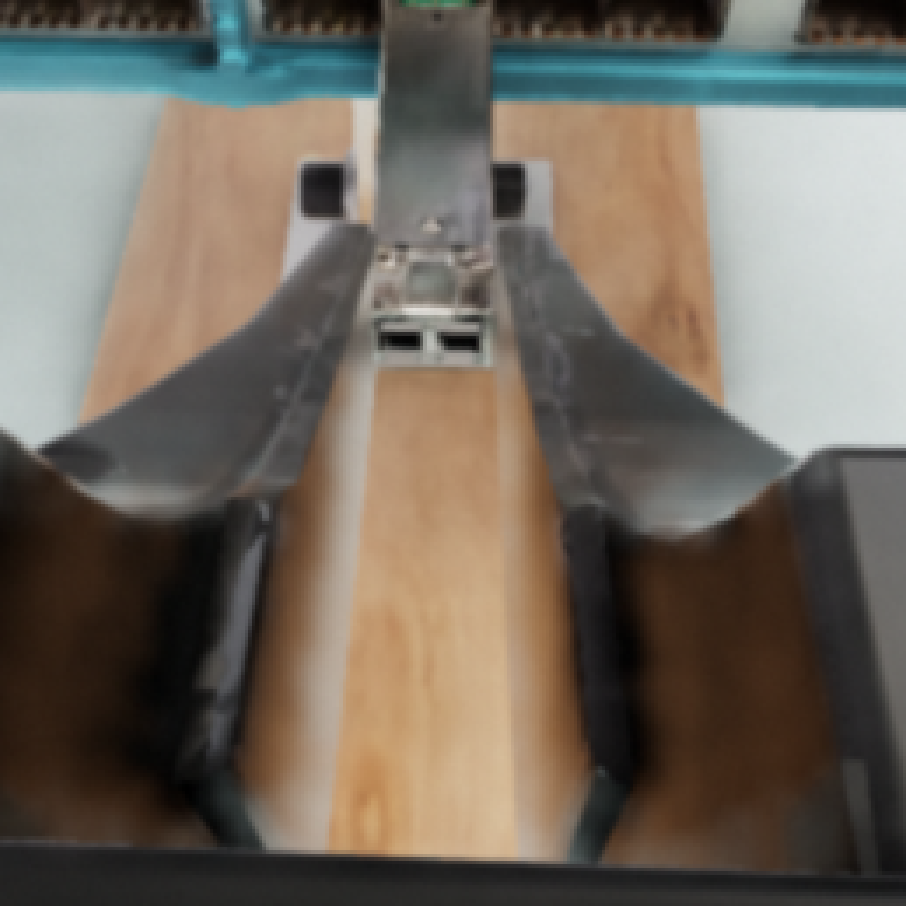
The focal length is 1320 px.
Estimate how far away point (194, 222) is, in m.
0.51
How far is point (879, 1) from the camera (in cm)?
17.3
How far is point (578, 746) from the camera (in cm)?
6.4
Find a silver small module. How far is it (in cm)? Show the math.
Location: (432, 22)
Opposite edges: (375, 173), (493, 173)
Size in pixels = 493 - 375 = 118 px
Physical size ~ 1.3 cm
Distance from the camera = focal length * physical size / size in pixels = 1320 * 1.3 / 118 = 14.5 cm
